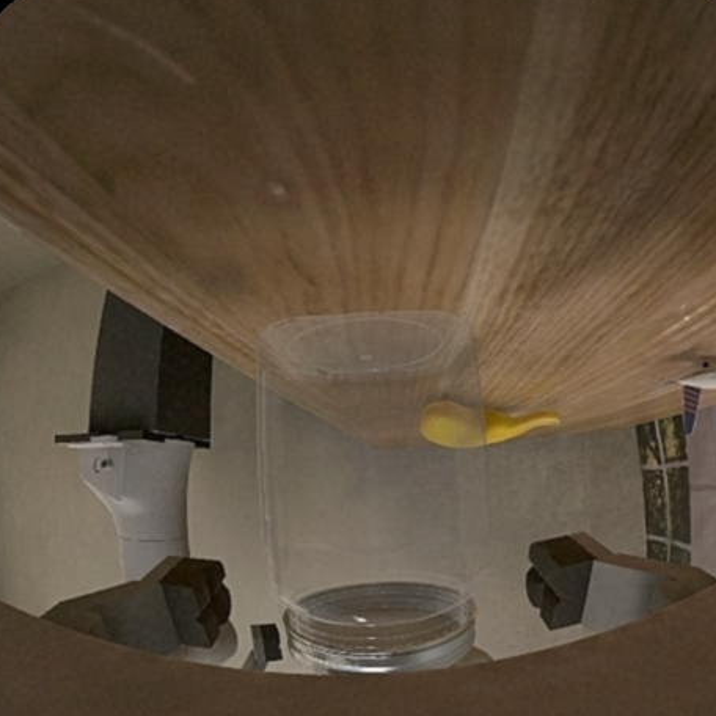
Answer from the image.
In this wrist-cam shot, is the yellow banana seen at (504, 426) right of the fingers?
yes

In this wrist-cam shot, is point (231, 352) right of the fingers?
no

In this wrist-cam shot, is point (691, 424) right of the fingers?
yes

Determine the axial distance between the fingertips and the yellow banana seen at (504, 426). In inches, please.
10.5 inches

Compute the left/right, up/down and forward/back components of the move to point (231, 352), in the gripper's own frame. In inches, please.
left 2.5 inches; up 2.4 inches; forward 3.0 inches

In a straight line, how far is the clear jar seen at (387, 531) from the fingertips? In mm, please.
26 millimeters

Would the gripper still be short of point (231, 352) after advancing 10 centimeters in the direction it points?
no

